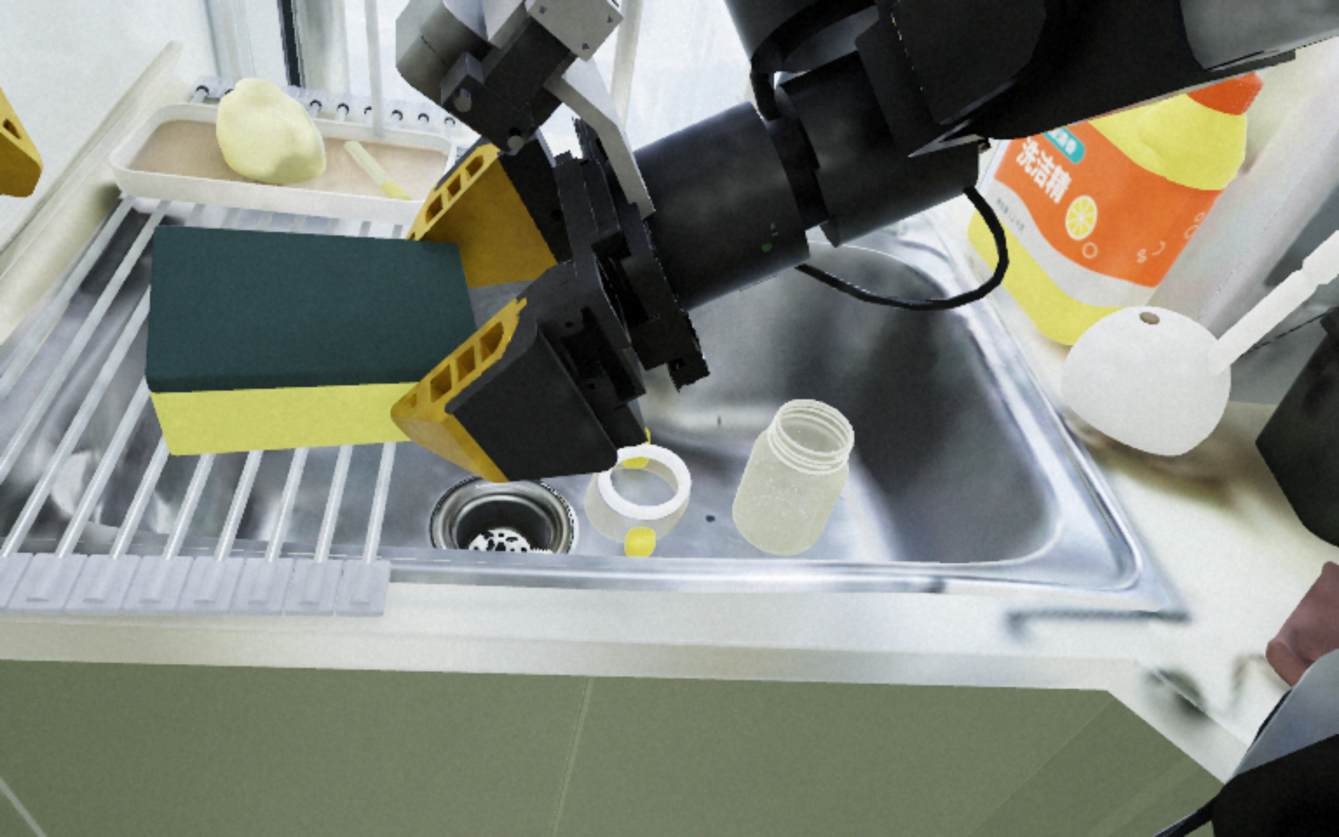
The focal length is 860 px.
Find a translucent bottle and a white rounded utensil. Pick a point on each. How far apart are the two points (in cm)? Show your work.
Translucent bottle: pixel (802, 462), depth ≈ 62.3 cm
White rounded utensil: pixel (1135, 391), depth ≈ 53.1 cm
Gap in the image plane ≈ 19.7 cm
Depth gap = 62.3 − 53.1 = 9.2 cm
Distance = √(gap in the image plane² + depth gap²) = √(19.7² + 9.2²) = 21.7 cm
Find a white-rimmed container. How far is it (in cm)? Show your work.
Location: (621, 527)
Edges: (603, 535), (675, 455)
Size in pixels = √((675 − 603)² + (535 − 455)²) = 108 px
Physical size ≈ 8.6 cm
Depth = focal length × physical size / size in pixels = 860 × 8.6 / 108 = 68.5 cm
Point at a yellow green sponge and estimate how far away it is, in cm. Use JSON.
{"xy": [292, 356], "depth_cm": 26.9}
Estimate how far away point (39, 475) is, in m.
0.389
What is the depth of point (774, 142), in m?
0.275
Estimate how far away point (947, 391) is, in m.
0.632
